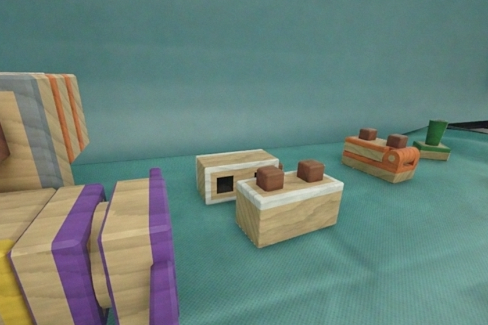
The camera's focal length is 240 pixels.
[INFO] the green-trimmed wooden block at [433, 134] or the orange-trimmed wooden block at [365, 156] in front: orange-trimmed wooden block
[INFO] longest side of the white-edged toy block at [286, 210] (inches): 3
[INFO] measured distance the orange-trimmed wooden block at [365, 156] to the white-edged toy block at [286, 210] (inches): 6
